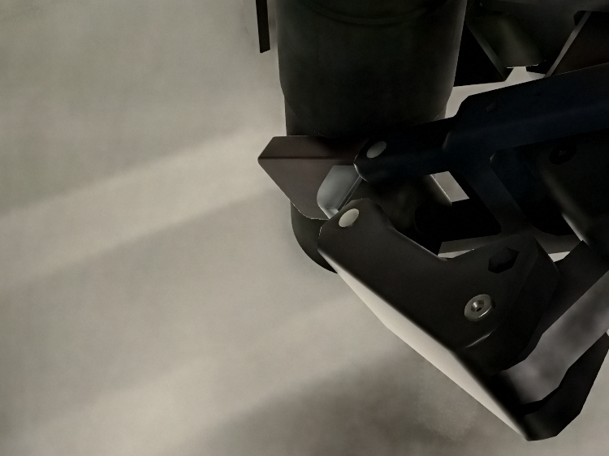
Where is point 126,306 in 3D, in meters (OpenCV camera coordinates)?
(-0.048, 0.021, 0.337)

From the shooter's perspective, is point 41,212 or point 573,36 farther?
point 41,212

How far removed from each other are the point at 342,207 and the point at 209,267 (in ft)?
0.295

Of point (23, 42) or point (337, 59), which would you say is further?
point (23, 42)

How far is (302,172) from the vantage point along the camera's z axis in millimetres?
282

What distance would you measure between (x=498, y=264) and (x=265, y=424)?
0.410ft

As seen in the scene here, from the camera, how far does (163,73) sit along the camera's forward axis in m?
0.373

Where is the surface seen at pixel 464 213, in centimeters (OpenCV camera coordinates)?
(3.3, -0.3, 26.2)

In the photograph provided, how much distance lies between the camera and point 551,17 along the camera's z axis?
25.8cm

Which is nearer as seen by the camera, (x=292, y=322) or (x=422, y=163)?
(x=422, y=163)

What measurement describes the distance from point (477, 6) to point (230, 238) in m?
0.101

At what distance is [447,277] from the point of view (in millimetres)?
212

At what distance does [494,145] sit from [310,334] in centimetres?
11.3

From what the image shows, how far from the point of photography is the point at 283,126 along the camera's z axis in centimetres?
36.2

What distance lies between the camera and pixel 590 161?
21.5cm

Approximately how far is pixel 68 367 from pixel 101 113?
0.080 m

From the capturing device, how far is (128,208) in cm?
35.1

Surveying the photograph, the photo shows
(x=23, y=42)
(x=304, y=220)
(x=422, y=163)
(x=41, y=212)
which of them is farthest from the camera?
(x=23, y=42)

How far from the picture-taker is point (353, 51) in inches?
9.55

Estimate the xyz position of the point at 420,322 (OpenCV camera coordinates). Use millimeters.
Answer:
(19, 16, 209)

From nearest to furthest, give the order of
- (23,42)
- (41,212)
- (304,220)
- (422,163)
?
(422,163) → (304,220) → (41,212) → (23,42)

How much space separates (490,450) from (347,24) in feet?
0.419

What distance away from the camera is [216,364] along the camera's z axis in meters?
0.328
